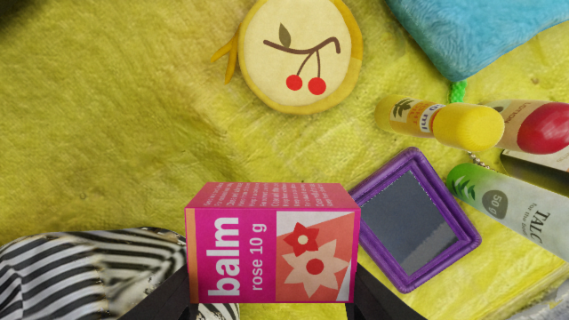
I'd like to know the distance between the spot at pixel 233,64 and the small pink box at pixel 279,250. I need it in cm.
17.6
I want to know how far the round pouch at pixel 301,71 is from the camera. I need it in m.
0.216
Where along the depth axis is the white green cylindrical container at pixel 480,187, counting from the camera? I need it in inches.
8.5
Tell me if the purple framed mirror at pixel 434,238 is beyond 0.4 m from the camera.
No.
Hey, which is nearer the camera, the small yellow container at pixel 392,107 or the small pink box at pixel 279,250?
small pink box
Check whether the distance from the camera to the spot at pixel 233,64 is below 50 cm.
Yes.
